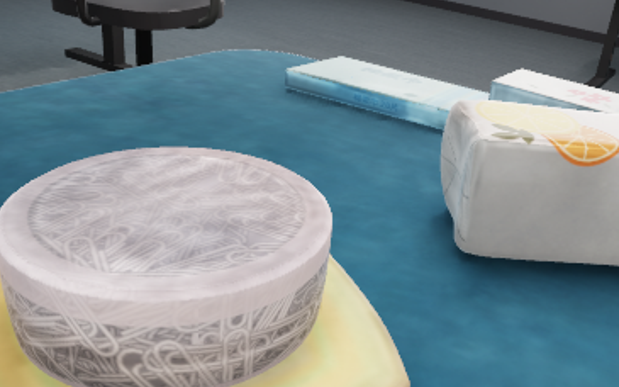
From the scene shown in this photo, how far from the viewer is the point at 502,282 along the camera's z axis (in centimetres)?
24.7

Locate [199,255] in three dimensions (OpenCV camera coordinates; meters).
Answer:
(-0.019, 0.011, 0.114)

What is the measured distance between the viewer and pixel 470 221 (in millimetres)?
252

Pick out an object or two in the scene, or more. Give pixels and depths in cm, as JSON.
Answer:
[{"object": "pale blue package", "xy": [433, 97], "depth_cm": 41.8}, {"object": "small round container", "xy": [144, 381], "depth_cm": 11.1}, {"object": "white carton", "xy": [516, 173], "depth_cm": 23.9}]

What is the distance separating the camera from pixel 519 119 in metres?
0.255

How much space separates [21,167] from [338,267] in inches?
8.28

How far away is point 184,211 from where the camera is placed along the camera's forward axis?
128 mm

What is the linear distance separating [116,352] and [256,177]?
0.167 feet

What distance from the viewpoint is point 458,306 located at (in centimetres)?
23.1

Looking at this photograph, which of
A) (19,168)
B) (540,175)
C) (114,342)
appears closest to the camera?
(114,342)

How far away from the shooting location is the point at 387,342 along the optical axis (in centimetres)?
13.0

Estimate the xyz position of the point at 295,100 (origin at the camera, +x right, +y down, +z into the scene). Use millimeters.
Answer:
(-8, -62, 432)

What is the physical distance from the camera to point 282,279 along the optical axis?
0.112 metres

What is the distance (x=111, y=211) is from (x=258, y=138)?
24.2cm

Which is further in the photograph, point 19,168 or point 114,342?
point 19,168

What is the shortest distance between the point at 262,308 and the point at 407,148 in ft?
0.888

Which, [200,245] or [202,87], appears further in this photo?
[202,87]

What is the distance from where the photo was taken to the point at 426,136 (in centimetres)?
39.1
